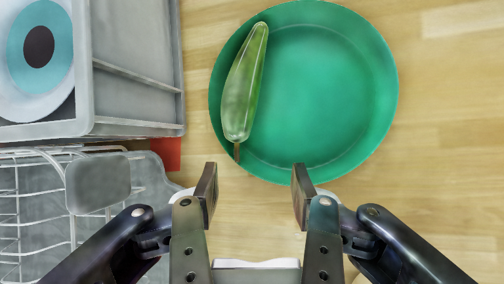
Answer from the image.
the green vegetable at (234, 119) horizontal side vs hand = left
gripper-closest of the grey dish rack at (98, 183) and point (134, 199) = grey dish rack
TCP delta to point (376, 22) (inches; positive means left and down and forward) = (-4.9, -4.0, +4.8)
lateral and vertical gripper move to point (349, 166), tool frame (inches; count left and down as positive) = (-3.6, +1.0)
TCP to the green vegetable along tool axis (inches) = 3.1
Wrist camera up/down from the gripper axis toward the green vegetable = up
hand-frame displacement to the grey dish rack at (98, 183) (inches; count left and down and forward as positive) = (+4.6, +0.7, +0.5)
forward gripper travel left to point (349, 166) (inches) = 2.1
